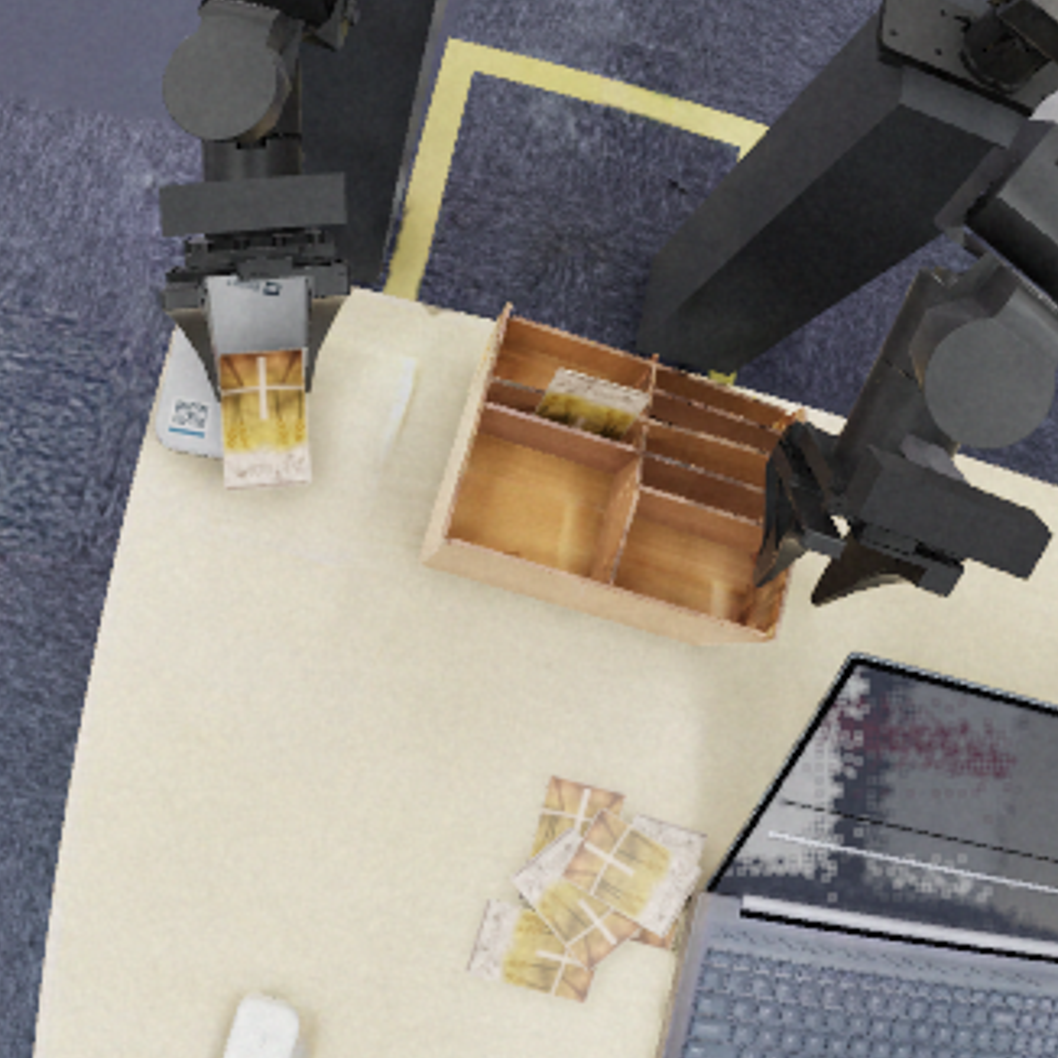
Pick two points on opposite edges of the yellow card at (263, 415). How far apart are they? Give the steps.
True span ≈ 8.7 cm
Edge pixels: (260, 350), (268, 489)
Span in pixels = √((268 - 260)² + (489 - 350)²) = 139 px
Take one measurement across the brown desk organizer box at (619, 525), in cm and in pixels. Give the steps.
True span ≈ 16.1 cm
Edge pixels: (593, 616), (667, 367)
Span in pixels = √((667 - 593)² + (616 - 367)²) = 260 px
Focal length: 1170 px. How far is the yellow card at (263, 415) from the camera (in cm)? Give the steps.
Depth = focal length · true span / span in pixels = 1170 · 8.7 / 139 = 73.2 cm
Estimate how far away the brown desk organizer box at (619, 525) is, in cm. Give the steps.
Depth = focal length · true span / span in pixels = 1170 · 16.1 / 260 = 72.5 cm
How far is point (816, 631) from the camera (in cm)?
81.4
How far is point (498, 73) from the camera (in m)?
1.524
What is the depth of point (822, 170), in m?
0.964
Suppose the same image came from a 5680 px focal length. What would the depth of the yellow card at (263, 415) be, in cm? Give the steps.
Depth = focal length · true span / span in pixels = 5680 · 8.7 / 139 = 355.5 cm
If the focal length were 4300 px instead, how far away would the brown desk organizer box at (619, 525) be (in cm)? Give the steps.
Depth = focal length · true span / span in pixels = 4300 · 16.1 / 260 = 266.3 cm
